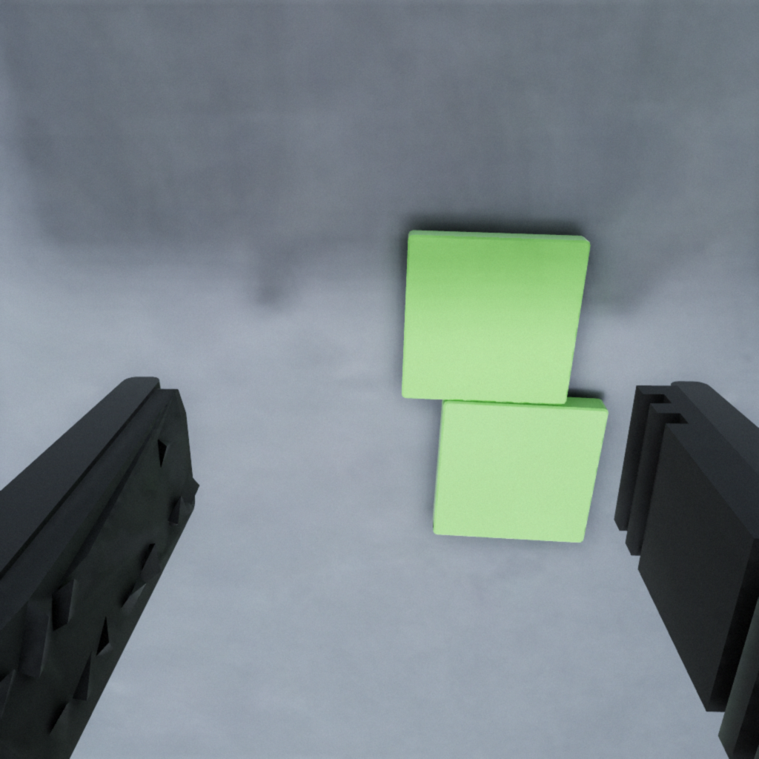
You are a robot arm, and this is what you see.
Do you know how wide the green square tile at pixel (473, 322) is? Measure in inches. 1.0in.
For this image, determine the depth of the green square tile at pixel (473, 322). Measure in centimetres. 10.0cm.
